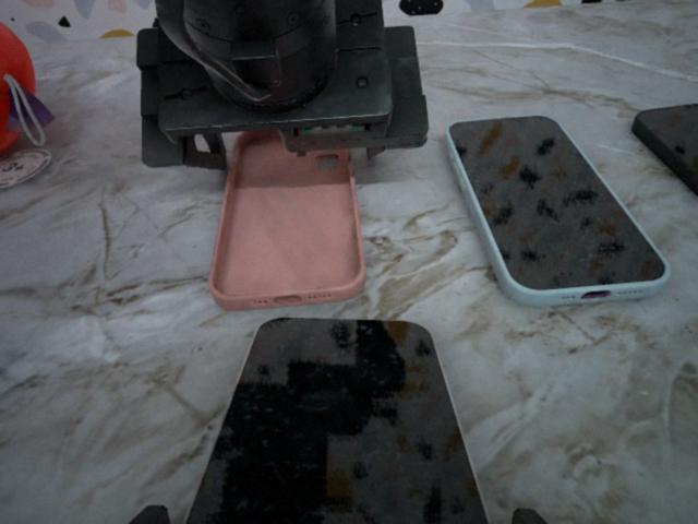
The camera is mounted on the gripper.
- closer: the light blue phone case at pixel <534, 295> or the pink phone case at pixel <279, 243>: The light blue phone case
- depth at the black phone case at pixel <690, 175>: 251 mm
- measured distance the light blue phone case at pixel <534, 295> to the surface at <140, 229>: 210 mm
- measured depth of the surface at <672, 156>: 264 mm
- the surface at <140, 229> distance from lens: 256 mm
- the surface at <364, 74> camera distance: 197 mm
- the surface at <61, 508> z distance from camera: 153 mm
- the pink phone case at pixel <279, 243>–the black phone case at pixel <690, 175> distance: 230 mm
